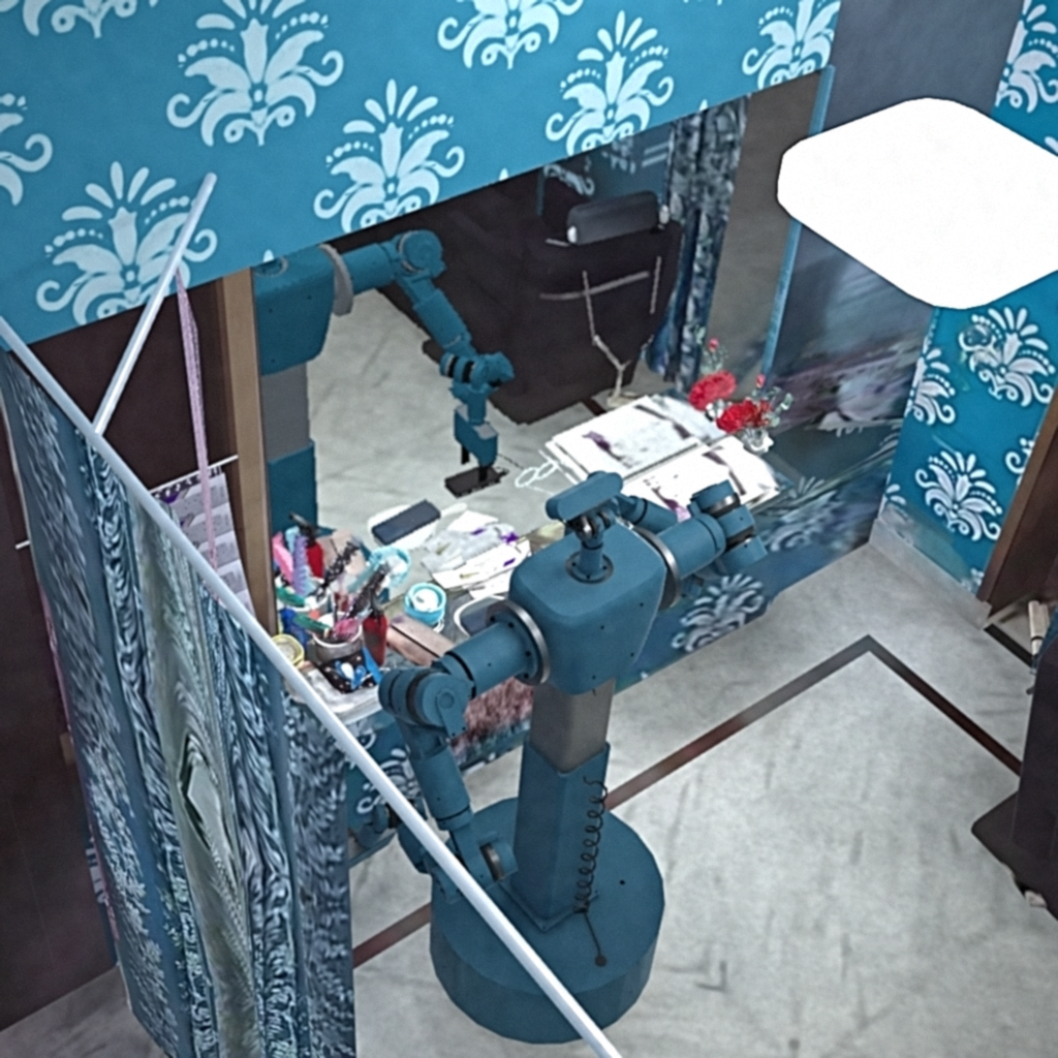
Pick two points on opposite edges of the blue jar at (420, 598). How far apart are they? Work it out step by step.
Actual size ≈ 10.2 cm
Edge pixels: (407, 590), (444, 613)
Size in the image = √((444 - 407)² + (613 - 590)²) = 44 px
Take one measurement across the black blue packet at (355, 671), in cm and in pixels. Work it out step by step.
Actual size ≈ 10.9 cm
Edge pixels: (328, 681), (375, 665)
Size in the image = √((375 - 328)² + (681 - 665)²) = 50 px
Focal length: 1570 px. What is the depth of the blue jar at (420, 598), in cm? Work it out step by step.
Distance = focal length · actual size / size in the image = 1570 · 10.2 / 44 = 364.0 cm
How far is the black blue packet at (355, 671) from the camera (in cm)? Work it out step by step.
Distance = focal length · actual size / size in the image = 1570 · 10.9 / 50 = 342.3 cm
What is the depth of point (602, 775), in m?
3.380
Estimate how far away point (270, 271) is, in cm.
284.1
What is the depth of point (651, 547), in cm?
302.9
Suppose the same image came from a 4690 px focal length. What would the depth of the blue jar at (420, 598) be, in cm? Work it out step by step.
Distance = focal length · actual size / size in the image = 4690 · 10.2 / 44 = 1087.2 cm
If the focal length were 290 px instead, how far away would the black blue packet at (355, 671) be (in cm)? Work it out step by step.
Distance = focal length · actual size / size in the image = 290 · 10.9 / 50 = 63.2 cm
